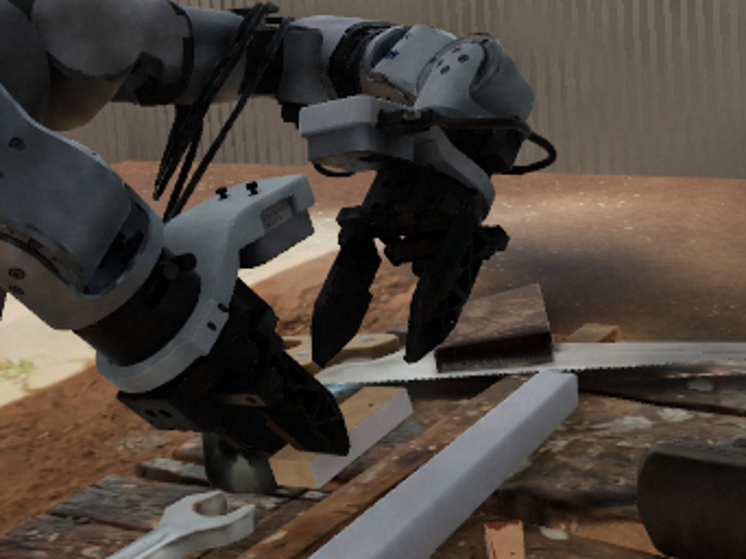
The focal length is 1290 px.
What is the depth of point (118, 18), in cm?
77.5
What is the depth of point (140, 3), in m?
0.802
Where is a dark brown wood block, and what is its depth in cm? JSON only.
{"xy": [502, 328], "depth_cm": 96.0}
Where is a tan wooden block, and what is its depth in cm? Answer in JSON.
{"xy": [387, 407], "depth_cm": 62.3}
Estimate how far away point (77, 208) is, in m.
0.482
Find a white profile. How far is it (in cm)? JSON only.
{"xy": [459, 485], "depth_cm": 71.1}
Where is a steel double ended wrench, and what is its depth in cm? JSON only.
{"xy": [184, 520], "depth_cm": 71.6}
